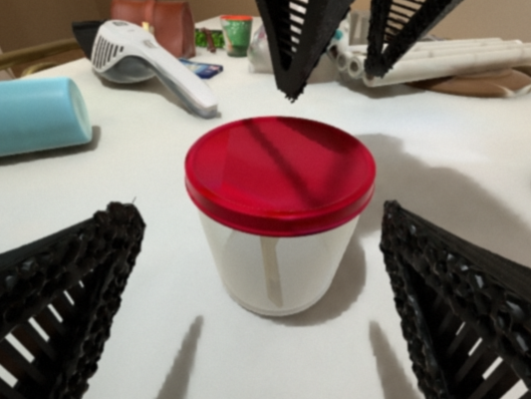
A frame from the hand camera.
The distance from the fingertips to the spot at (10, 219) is 9.3 in.
